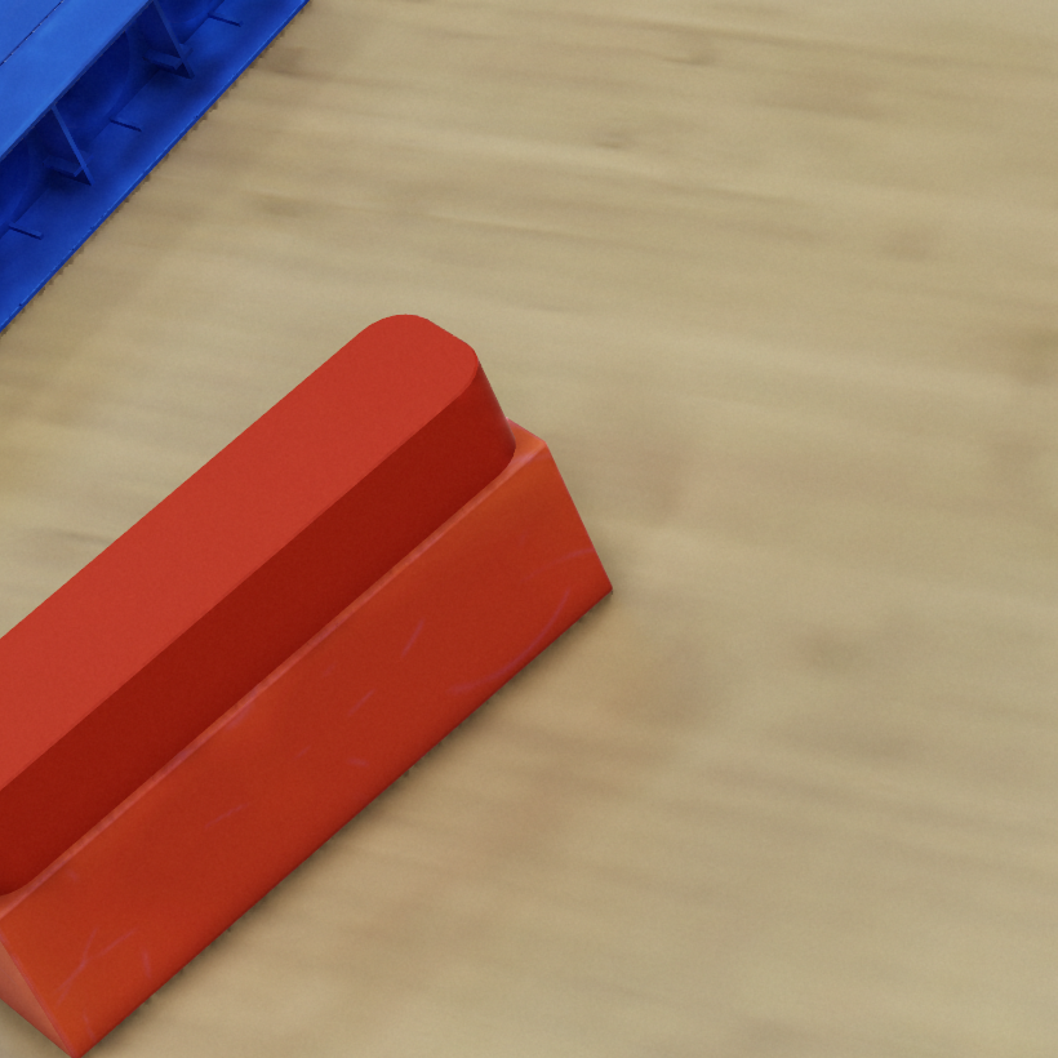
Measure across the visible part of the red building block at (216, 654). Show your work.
True size ≈ 6.5 cm
Endpoints: (117, 538), (356, 816)
Apparent size = √((356 − 117)² + (816 − 538)²) = 367 px
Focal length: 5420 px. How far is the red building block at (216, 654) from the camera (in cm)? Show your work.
Depth = focal length × true size / apparent size = 5420 × 6.5 / 367 = 96.0 cm
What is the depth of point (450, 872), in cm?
91.4
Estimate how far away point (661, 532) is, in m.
0.950
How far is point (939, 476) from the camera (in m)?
0.935
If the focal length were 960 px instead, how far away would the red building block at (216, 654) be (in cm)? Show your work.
Depth = focal length × true size / apparent size = 960 × 6.5 / 367 = 17.0 cm
